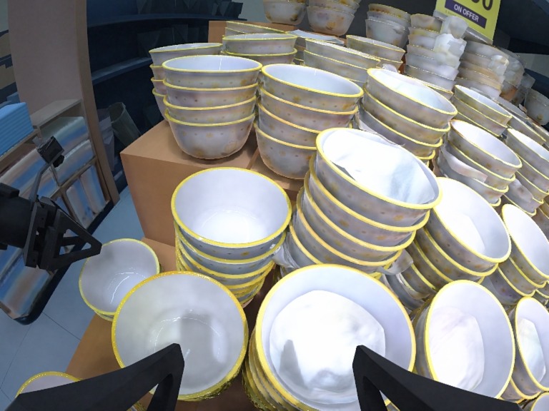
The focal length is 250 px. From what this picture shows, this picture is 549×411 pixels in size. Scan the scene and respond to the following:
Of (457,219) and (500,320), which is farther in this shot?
(457,219)

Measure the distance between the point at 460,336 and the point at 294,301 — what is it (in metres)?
0.185

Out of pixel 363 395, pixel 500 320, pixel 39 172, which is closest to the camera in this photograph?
pixel 363 395

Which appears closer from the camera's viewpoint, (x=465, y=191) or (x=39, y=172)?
(x=39, y=172)

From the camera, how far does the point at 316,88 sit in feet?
1.008

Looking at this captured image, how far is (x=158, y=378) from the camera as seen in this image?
0.224 feet

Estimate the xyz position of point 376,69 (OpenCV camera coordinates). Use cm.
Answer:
(13.0, -17.4, 26.4)

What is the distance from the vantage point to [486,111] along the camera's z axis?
0.863 ft

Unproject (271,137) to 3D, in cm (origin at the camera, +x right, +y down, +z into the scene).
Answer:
(-0.3, -7.4, 26.2)

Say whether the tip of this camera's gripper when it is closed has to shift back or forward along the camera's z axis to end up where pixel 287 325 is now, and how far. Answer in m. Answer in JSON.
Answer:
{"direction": "forward", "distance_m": 0.092}

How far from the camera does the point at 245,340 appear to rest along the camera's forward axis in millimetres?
177

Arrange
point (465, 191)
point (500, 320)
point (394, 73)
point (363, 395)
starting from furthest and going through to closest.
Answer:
point (394, 73) → point (465, 191) → point (500, 320) → point (363, 395)

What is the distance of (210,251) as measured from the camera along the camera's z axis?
0.687 ft

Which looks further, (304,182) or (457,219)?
(457,219)

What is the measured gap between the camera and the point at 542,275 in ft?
0.470

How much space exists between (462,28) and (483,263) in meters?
0.402

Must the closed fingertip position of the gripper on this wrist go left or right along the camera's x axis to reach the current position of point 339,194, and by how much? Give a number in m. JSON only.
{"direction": "right", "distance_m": 0.050}

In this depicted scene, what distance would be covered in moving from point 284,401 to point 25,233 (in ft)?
0.941

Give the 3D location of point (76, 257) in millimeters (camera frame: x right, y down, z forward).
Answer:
(-231, 60, 218)

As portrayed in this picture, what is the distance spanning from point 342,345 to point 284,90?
9.50 inches

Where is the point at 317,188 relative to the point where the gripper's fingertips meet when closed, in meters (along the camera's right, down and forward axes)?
(0.036, -0.082, 0.098)

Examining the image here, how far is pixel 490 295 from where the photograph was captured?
16.1cm

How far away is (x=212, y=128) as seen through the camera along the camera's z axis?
25.1 centimetres

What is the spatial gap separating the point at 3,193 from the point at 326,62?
1.375 ft

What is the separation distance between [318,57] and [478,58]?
34.5 centimetres

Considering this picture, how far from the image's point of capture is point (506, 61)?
0.262 metres

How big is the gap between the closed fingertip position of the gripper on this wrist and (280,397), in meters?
0.060
